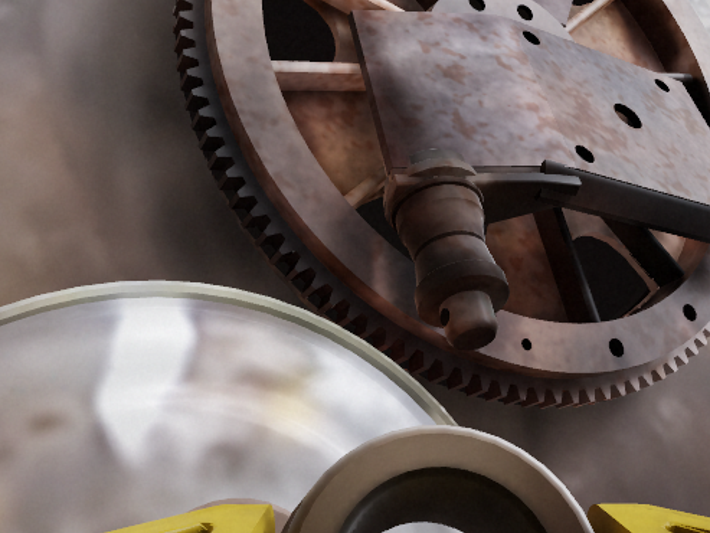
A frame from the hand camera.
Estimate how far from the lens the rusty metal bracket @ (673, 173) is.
about 37.1 centimeters

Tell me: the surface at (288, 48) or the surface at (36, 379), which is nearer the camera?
the surface at (36, 379)

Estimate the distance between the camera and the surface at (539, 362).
about 33.2 centimeters

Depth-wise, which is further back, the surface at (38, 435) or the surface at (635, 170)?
the surface at (635, 170)

